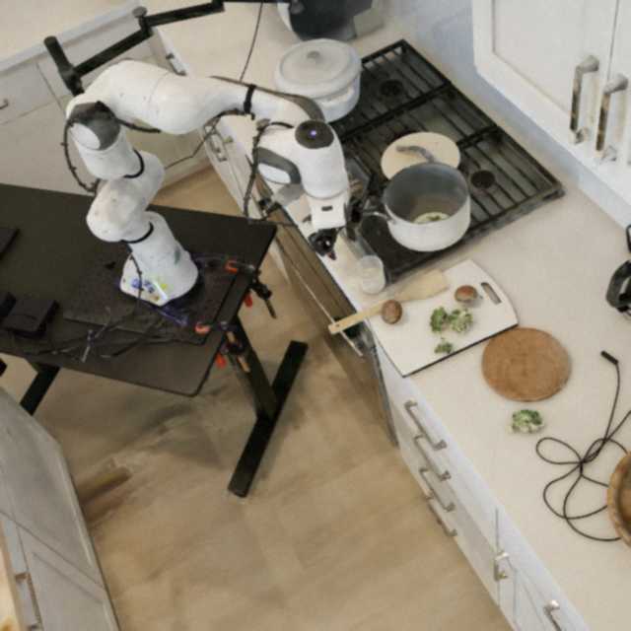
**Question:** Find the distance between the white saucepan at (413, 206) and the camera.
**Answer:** In camera coordinates, the white saucepan at (413, 206) has a depth of 1.95 metres.

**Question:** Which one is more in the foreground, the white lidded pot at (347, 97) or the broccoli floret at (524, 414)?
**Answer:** Between the white lidded pot at (347, 97) and the broccoli floret at (524, 414), the one that comes first in depth is the broccoli floret.

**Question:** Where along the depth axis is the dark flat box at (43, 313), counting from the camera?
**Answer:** From the lens, the dark flat box at (43, 313) is about 2.23 metres away.

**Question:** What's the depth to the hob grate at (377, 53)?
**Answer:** Relative to the camera, the hob grate at (377, 53) sits at a depth of 2.34 metres.

